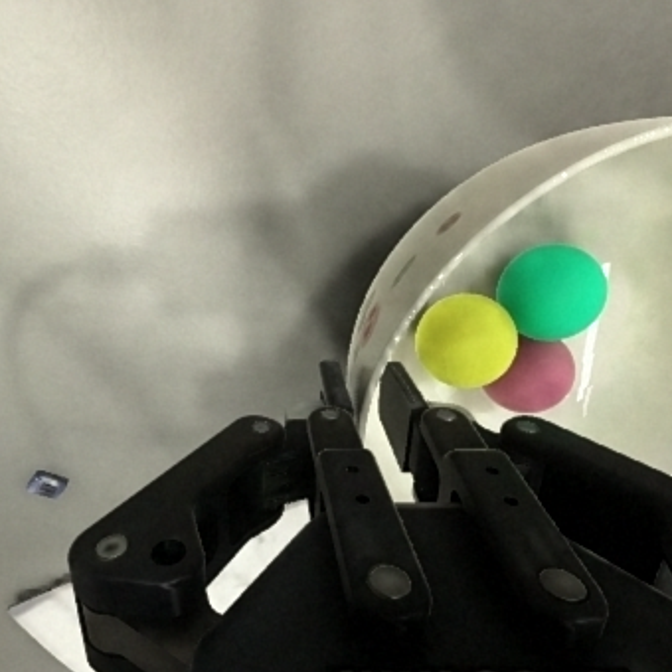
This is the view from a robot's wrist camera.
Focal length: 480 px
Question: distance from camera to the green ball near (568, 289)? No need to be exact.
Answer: The range from the camera to the green ball near (568, 289) is 8 inches.

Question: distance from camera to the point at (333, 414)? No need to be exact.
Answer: The range from the camera to the point at (333, 414) is 5 inches.

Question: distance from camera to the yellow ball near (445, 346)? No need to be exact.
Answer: The range from the camera to the yellow ball near (445, 346) is 8 inches.

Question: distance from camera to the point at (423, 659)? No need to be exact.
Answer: The range from the camera to the point at (423, 659) is 3 inches.

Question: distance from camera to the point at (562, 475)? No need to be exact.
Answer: The range from the camera to the point at (562, 475) is 5 inches.

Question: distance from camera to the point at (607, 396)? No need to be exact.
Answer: The range from the camera to the point at (607, 396) is 10 inches.

